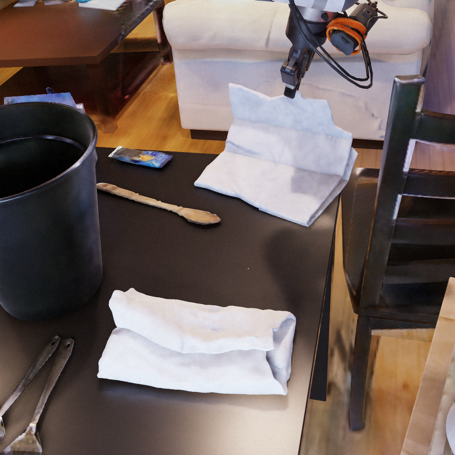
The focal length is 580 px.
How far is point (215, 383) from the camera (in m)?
0.777
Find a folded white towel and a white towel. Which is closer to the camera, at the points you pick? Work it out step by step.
Folded white towel: at (187, 333), depth ≈ 80.0 cm
White towel: at (283, 159), depth ≈ 119.7 cm
Compare the depths: 80.0 < 119.7
Answer: folded white towel
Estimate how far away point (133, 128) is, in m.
2.947
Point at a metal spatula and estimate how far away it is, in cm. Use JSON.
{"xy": [30, 434], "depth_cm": 75.3}
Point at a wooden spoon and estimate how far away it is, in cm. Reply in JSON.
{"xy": [187, 213], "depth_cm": 110.0}
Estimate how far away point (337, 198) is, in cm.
111.2
